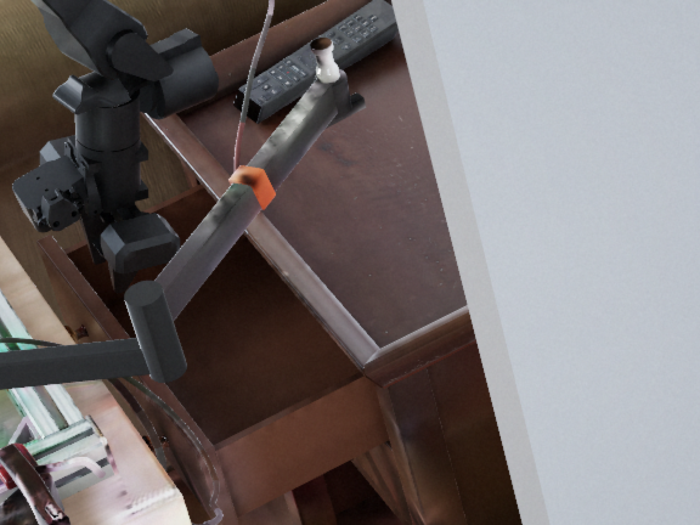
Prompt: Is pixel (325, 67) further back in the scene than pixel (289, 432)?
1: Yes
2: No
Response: 2

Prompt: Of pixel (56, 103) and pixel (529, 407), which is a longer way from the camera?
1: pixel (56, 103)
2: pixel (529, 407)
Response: 1

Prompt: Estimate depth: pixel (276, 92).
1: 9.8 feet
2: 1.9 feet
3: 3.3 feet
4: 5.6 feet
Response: 1

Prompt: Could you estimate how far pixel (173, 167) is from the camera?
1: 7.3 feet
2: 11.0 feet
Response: 2

